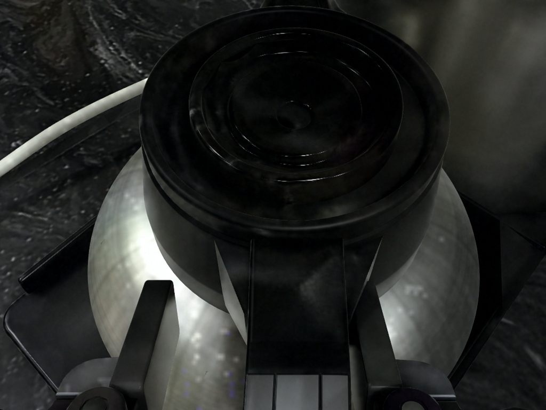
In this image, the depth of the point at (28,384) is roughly 27.2 centimetres.
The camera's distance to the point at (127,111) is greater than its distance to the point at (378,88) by 24.3 centimetres.
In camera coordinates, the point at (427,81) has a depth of 14.9 centimetres.
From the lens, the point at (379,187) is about 13.6 centimetres away.
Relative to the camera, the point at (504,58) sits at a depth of 22.4 centimetres.
